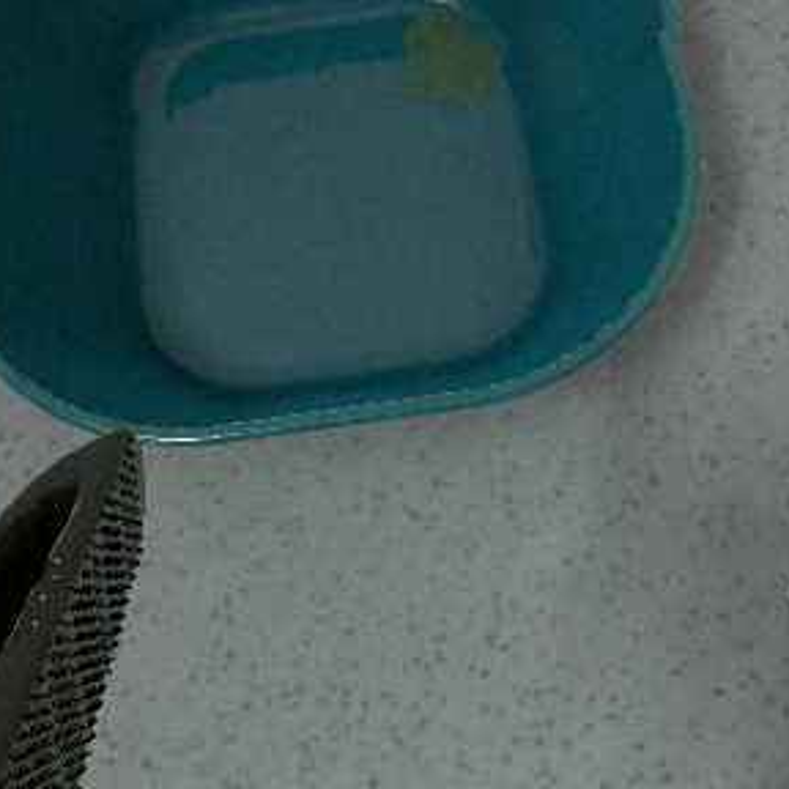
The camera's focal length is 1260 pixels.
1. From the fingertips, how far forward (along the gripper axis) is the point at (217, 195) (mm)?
295 mm.
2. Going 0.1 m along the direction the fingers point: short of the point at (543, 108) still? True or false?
True.
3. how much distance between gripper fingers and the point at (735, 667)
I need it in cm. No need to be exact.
28 cm.
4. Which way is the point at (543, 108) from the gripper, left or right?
Right.
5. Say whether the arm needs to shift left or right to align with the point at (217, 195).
Left.
